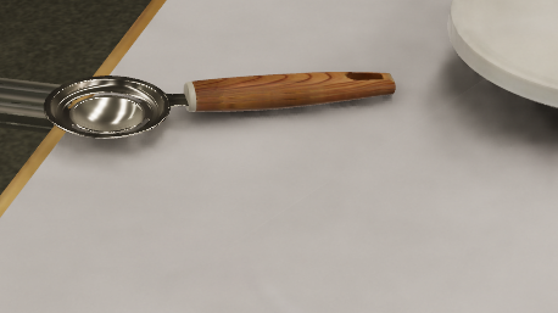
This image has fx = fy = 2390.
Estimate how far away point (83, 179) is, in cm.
131.8
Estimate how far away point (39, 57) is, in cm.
278.8
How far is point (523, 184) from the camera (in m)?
1.303
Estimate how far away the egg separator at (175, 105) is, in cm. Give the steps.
True size: about 16.5 cm
Edge pixels: (44, 108), (330, 103)
Apparent size = sqrt((330 - 44)^2 + (108 - 103)^2) = 286 px
Depth = focal length * true size / apparent size = 2390 * 16.5 / 286 = 137.9 cm
